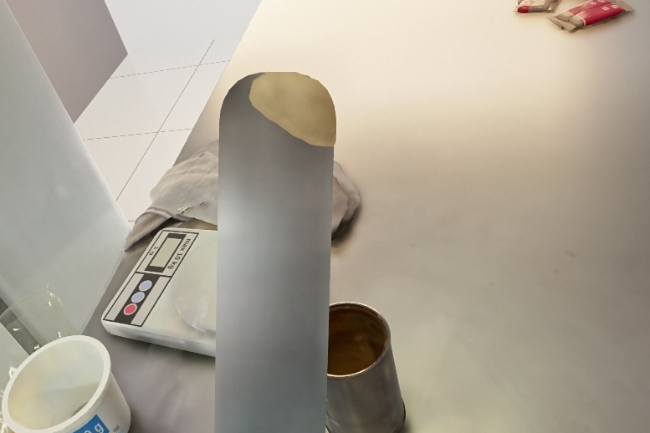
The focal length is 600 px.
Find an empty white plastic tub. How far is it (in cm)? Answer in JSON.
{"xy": [79, 400], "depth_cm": 58.1}
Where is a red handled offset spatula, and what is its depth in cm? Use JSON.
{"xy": [285, 135], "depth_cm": 14.3}
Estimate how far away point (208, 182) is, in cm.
78.0
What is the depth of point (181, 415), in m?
0.547
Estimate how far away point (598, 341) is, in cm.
48.4
